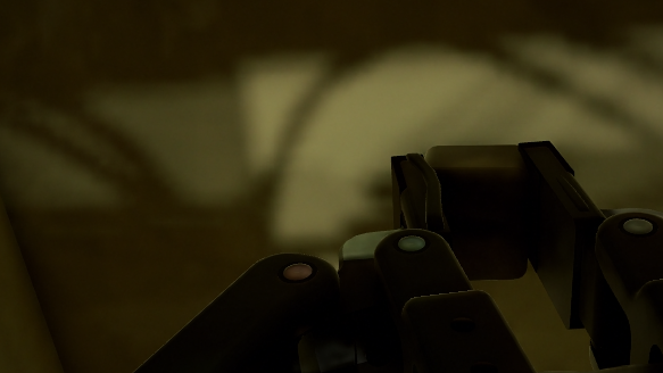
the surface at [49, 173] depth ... 202 mm
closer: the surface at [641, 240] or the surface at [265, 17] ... the surface at [641, 240]
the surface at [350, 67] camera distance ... 190 mm
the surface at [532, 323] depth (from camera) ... 240 mm
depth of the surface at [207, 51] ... 186 mm
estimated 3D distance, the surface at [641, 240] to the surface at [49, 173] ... 144 mm
